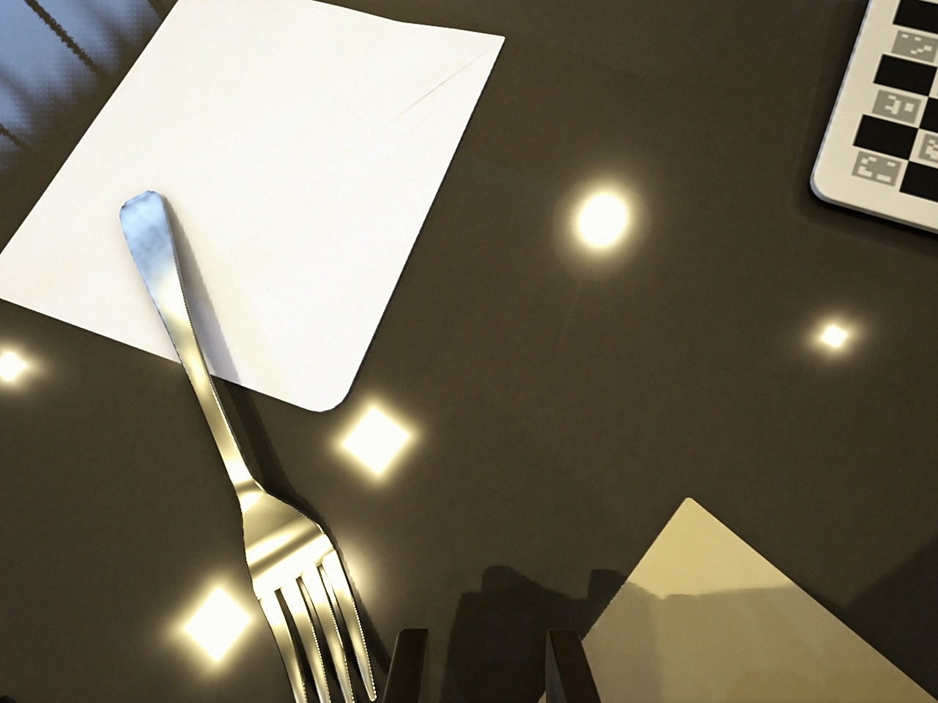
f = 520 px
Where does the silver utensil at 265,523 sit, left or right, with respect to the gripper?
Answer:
left
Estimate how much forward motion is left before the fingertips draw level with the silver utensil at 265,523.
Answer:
around 4.7 centimeters
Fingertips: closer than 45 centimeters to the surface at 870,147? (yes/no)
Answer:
yes
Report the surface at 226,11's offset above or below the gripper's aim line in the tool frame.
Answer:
up by 21.1 centimeters
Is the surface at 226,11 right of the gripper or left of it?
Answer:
left
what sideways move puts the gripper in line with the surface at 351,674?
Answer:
left by 3.8 centimeters
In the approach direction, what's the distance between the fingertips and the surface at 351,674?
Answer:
around 2.9 centimeters
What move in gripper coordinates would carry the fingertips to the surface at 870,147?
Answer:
right by 13.5 centimeters; up by 13.6 centimeters; forward by 7.6 centimeters
